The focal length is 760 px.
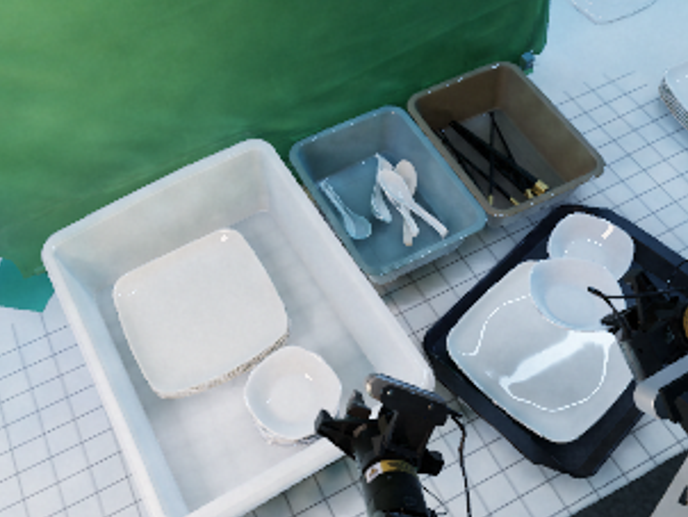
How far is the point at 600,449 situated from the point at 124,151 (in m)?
0.834

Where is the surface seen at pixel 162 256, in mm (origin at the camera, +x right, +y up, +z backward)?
(-300, 4, -1247)

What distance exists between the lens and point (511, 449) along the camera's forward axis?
3.702 feet

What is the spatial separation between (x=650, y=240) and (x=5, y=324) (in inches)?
42.04

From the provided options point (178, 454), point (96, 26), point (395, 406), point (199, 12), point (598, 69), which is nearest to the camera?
point (395, 406)

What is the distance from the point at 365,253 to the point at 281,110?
0.285 metres

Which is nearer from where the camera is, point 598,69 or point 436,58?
point 436,58

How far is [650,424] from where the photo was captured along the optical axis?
3.755 feet

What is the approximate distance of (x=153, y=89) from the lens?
3.651 ft

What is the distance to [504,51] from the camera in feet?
4.805

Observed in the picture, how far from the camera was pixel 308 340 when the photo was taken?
47.94 inches

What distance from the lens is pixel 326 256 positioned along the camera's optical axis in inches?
45.74

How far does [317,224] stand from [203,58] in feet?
0.997

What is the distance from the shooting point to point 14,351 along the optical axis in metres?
1.223

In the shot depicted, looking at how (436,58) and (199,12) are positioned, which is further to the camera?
(436,58)

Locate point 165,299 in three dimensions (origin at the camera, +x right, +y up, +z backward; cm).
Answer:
(-28.9, -6.5, -122.2)

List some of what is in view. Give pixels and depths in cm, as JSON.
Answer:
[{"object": "brown bin", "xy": [484, 87], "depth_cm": 141.7}, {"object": "blue bin", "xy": [336, 156], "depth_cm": 136.3}]

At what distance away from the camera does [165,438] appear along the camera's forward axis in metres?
1.137
